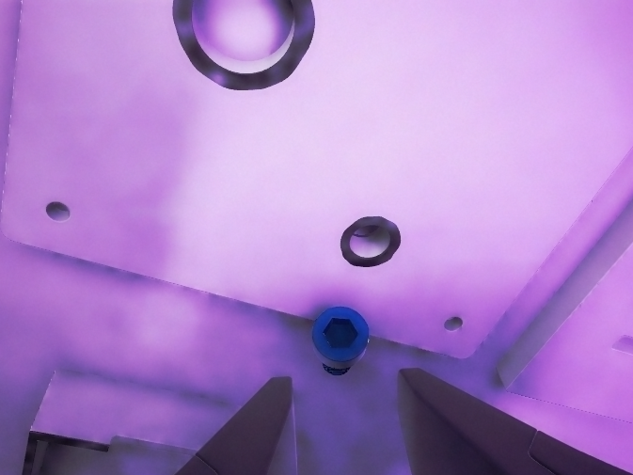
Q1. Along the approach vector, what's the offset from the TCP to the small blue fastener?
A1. 15 millimeters

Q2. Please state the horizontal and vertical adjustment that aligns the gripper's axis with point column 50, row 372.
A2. 73 millimeters left and 12 millimeters down

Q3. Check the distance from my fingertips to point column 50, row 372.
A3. 83 millimeters

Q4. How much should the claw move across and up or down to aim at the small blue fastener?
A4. 0 millimeters left and 4 millimeters up

